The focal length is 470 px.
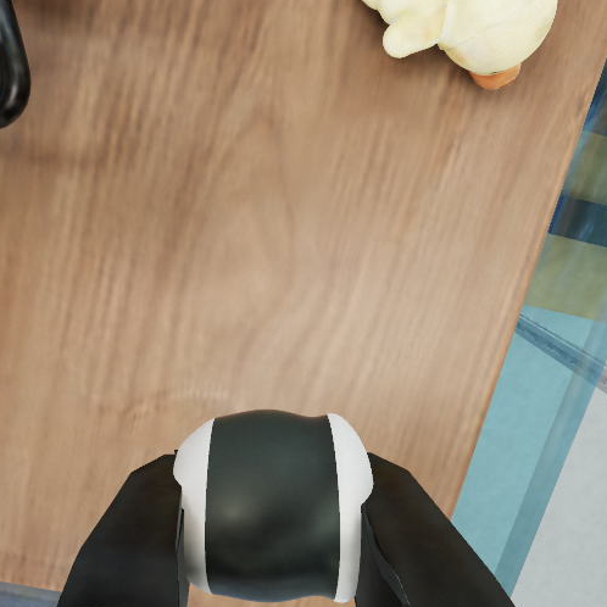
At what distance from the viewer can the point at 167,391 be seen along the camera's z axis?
196 mm

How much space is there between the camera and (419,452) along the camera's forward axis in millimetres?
217

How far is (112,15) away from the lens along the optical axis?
0.493 feet

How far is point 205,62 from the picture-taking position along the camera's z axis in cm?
15.9

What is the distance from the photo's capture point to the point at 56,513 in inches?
8.17

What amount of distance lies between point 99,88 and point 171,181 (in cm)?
4.1

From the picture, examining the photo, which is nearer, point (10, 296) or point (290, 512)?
point (290, 512)

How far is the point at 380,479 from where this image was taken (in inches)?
3.75

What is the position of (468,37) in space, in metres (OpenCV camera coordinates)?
(0.050, -0.082, 0.141)

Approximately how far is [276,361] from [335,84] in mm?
110

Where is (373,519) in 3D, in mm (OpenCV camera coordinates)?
(11, 35, 85)

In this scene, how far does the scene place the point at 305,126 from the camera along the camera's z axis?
17.0 cm

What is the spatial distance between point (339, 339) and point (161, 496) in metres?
0.120

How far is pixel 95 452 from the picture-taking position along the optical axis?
0.201 m

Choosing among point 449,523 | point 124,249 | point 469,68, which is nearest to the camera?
point 449,523

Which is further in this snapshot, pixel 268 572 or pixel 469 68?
pixel 469 68

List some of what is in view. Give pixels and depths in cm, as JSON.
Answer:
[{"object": "yellow duck", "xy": [457, 1], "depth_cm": 13.9}]
